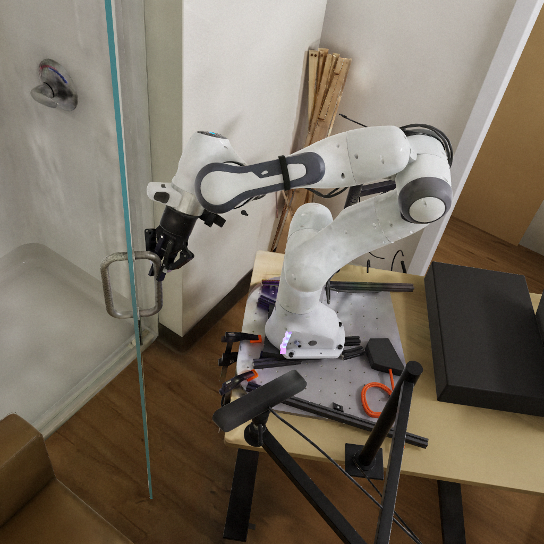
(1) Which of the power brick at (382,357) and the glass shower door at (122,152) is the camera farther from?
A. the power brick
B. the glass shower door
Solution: A. the power brick
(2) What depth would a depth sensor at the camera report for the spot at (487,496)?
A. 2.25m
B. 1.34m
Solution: A. 2.25m
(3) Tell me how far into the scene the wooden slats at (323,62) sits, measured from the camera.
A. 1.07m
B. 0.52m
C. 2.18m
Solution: C. 2.18m
